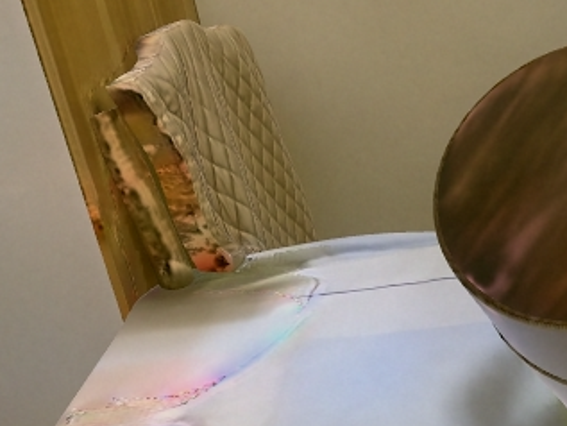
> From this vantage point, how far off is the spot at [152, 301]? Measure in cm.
69.4 centimeters
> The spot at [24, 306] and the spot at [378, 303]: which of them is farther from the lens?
The spot at [24, 306]
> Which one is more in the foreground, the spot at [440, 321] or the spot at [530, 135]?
The spot at [530, 135]
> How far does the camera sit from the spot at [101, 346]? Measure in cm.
71.0 centimeters
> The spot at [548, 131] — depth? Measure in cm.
26.8 centimeters
